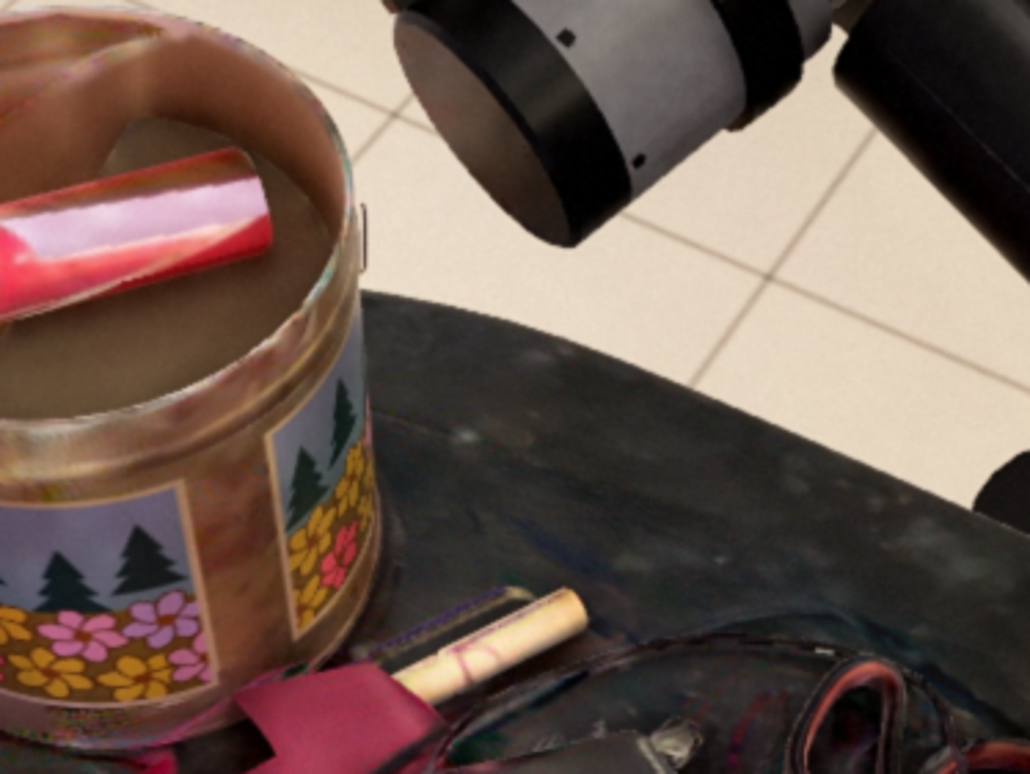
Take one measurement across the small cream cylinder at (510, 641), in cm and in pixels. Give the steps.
Real size ≈ 5.5 cm
Opposite edges: (412, 691), (582, 606)
Size in the image = √((582 - 412)² + (691 - 606)²) = 190 px
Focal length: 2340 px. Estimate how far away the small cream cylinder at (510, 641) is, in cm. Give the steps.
Depth = focal length · real size / size in the image = 2340 · 5.5 / 190 = 67.7 cm
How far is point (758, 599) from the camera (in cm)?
68.7
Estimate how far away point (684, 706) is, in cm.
66.4
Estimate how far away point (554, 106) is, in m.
0.504
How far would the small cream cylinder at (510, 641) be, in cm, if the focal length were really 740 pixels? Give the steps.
Depth = focal length · real size / size in the image = 740 · 5.5 / 190 = 21.4 cm
